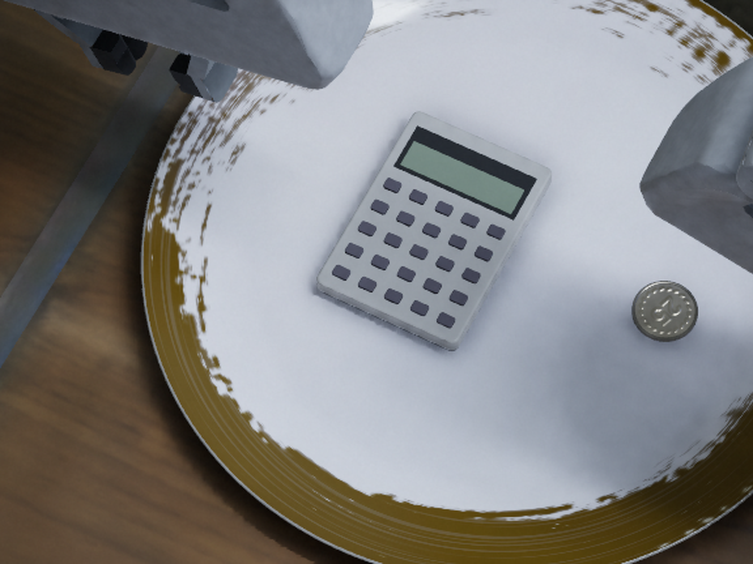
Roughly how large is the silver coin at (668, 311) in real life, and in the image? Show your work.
Actual span ~ 2.4 cm
Edges: (631, 311), (697, 311)
Apparent span = 697 - 631 = 66 px
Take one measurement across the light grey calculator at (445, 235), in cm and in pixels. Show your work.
Actual span ~ 5.9 cm
Edges: (366, 191), (503, 268)
Apparent span = sqrt((503 - 366)**2 + (268 - 191)**2) = 157 px
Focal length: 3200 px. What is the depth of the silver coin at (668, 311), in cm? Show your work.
Distance = focal length * actual span / apparent span = 3200 * 2.4 / 66 = 116.4 cm
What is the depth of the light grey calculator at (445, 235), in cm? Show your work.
Distance = focal length * actual span / apparent span = 3200 * 5.9 / 157 = 120.3 cm
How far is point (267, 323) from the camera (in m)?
1.16
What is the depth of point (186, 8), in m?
1.07
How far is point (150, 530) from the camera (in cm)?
113.1
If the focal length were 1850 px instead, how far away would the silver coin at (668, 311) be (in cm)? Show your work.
Distance = focal length * actual span / apparent span = 1850 * 2.4 / 66 = 67.3 cm
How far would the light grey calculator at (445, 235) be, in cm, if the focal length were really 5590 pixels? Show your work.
Distance = focal length * actual span / apparent span = 5590 * 5.9 / 157 = 210.1 cm
